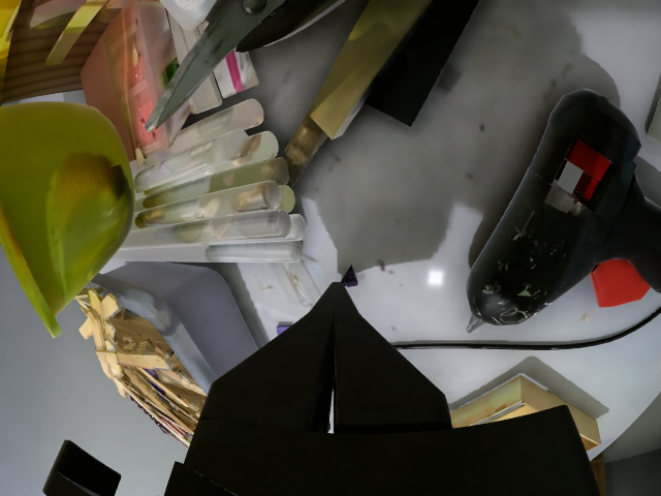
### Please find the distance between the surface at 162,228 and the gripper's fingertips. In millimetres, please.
97 millimeters.

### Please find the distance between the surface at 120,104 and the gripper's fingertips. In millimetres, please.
140 millimeters.

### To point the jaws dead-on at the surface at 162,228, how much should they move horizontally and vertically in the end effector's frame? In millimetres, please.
93 millimeters to the left, 18 millimeters up.

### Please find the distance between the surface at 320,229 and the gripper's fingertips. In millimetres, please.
28 millimeters.

